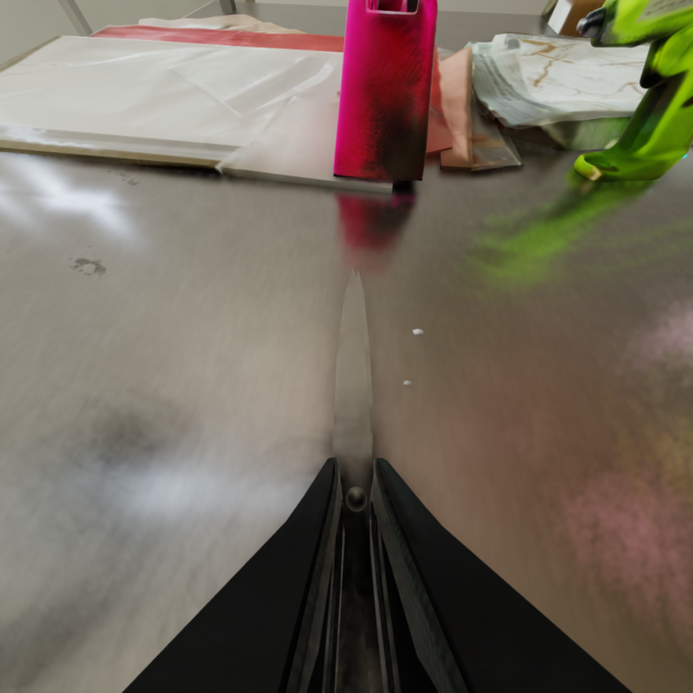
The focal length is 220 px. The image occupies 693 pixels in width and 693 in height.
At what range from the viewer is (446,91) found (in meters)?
0.32

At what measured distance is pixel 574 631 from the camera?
3.75 inches

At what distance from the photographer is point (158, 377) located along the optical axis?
143 millimetres

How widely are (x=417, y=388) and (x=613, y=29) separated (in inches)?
11.86

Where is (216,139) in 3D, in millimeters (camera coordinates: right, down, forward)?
(-147, -234, 254)

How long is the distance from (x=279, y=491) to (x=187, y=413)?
71 mm

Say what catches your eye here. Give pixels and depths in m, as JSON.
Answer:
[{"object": "white board", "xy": [65, 83], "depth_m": 0.310}, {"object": "pink tape dispenser", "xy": [395, 30], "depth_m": 0.149}]

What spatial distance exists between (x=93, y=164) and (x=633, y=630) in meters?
0.54

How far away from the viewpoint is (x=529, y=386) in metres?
0.14

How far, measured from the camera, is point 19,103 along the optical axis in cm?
28.8

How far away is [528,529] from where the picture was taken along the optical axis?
0.361ft

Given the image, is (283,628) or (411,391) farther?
(411,391)

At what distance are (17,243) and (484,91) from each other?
1.881ft

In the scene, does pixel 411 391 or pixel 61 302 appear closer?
pixel 411 391

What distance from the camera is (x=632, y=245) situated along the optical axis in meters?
0.20

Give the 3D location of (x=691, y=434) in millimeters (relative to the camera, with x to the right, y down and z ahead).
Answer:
(199, 51, 129)

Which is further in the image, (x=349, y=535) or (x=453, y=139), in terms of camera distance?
(x=453, y=139)

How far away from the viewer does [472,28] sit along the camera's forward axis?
0.49 metres
